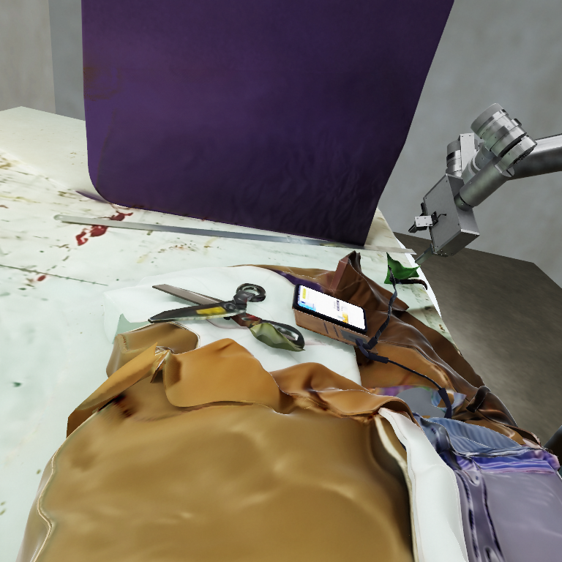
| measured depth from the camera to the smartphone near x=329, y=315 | 80.8 cm |
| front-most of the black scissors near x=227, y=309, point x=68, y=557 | Point x=68, y=557 |
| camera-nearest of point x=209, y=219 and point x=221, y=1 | Point x=221, y=1 |
